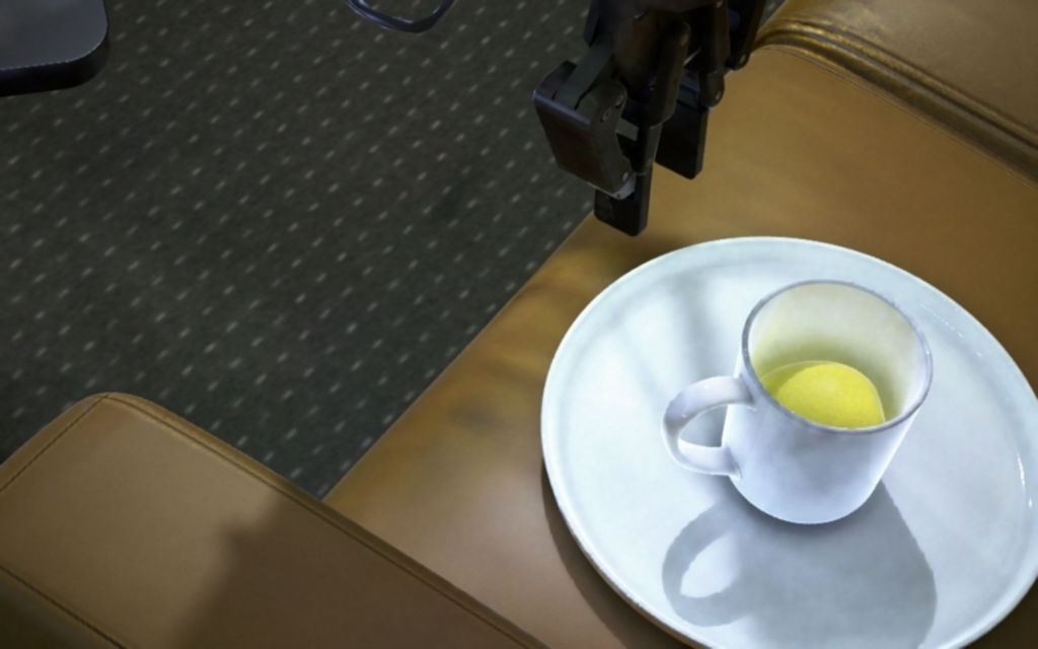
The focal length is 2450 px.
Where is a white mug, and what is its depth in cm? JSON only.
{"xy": [802, 484], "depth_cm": 117.7}
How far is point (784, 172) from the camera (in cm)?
138.7
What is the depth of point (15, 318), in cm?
189.7
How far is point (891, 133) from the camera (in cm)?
143.5
